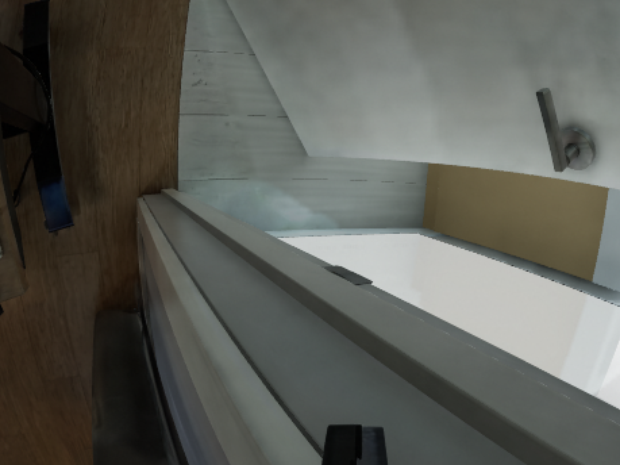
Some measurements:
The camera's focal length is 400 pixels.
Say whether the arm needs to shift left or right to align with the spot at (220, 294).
left
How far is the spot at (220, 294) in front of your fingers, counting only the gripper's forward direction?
0.204 m
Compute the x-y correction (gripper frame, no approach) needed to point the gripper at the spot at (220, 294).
left by 0.101 m, down by 0.021 m
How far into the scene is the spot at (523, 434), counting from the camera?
0.127 m
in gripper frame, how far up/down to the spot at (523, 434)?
down by 0.027 m
